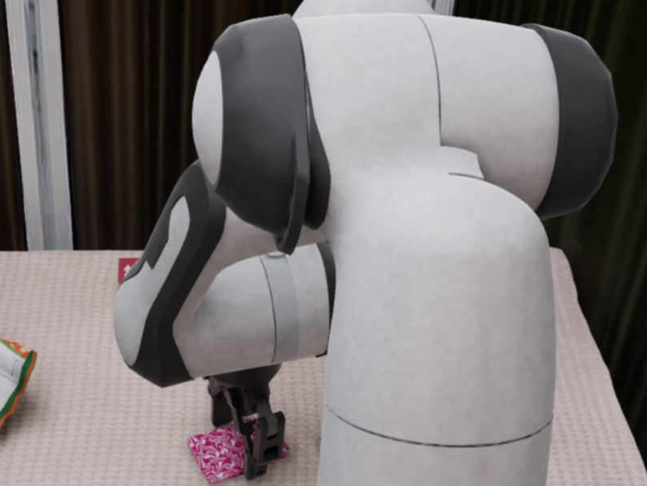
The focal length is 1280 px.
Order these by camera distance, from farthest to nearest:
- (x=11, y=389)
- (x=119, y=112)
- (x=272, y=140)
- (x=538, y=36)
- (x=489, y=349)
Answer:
(x=119, y=112), (x=11, y=389), (x=538, y=36), (x=272, y=140), (x=489, y=349)

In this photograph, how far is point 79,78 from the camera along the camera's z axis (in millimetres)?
1465

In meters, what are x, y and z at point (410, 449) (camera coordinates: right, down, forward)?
(0.038, 0.091, 0.565)

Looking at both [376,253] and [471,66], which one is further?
[471,66]

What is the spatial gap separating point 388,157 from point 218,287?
0.396 m

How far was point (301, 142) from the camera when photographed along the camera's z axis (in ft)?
1.941

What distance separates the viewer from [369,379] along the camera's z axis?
0.569m

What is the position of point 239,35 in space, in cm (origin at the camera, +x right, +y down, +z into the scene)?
(-4.0, -9.9, 61.6)

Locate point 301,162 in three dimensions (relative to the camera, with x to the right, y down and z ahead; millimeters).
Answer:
(-10, -37, 589)

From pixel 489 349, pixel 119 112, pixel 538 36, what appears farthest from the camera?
pixel 119 112

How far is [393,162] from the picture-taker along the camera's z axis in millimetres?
600

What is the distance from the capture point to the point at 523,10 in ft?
4.829

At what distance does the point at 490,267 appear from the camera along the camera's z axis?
21.76 inches

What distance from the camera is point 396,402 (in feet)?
1.847

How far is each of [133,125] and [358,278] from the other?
3.272 feet

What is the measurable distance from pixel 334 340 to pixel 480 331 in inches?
2.93

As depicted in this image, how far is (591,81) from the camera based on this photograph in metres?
0.636

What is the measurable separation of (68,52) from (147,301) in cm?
58.1

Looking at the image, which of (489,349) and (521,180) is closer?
(489,349)

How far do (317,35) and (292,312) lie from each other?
0.399 meters

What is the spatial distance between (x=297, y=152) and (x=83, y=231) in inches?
41.39

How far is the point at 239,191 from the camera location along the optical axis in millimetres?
615

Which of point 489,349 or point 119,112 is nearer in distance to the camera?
point 489,349
